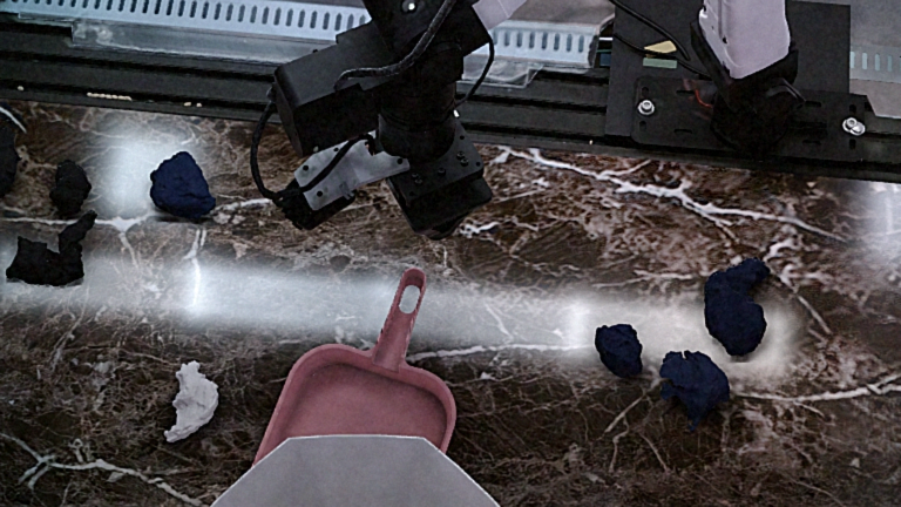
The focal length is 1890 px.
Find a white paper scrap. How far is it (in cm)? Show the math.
Location: (194, 384)
Edge pixels: (175, 400), (215, 408)
Size in pixels = sqrt((215 - 175)^2 + (408 - 400)^2) = 41 px
Real size ≈ 3.4 cm
Distance = focal length * real size / size in pixels = 1890 * 3.4 / 41 = 156.7 cm
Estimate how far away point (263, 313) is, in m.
1.565
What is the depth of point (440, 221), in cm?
140.6
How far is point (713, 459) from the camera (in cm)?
150.4
